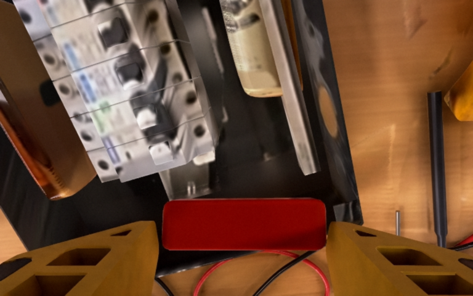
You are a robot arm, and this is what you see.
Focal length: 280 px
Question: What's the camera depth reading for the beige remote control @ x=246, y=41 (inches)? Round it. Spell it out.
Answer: Seven inches.

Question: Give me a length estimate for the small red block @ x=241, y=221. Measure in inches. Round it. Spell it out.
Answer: Two inches.

